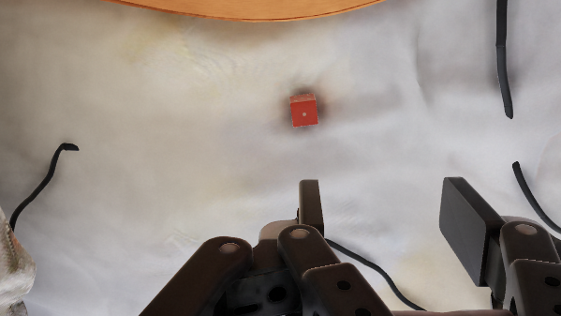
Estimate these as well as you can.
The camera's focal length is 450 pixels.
<question>How far away from the viewer does the black cable at pixel (501, 11) sit? No need to be exact. Use a full sentence.</question>
<answer>From the viewpoint of this photo, the black cable at pixel (501, 11) is 22 cm away.</answer>
<question>the depth at point (489, 268)? No need to be exact. Use a full sentence.</question>
<answer>From the lens, point (489, 268) is about 13 cm away.</answer>
<question>Looking at this photo, what's the depth of point (268, 282)? No need to be exact. Use a full sentence.</question>
<answer>In this image, the depth of point (268, 282) is roughly 12 cm.</answer>
<question>Compute the norm of the vector from point (489, 268) to the black cable at pixel (501, 11). No need to be exact. Use a full sentence.</question>
<answer>The estimated distance from the black cable at pixel (501, 11) to point (489, 268) is 15 cm.</answer>
<question>Any idea how far point (306, 215) is from point (490, 185)? No need to be exact. Use a full sentence.</question>
<answer>The segment joining point (306, 215) and point (490, 185) has a length of 23 cm.</answer>
<question>What is the true 3D distance from point (268, 282) to point (60, 251)? No need to be exact. Use a full sentence.</question>
<answer>The estimated distance from point (60, 251) to point (268, 282) is 30 cm.</answer>
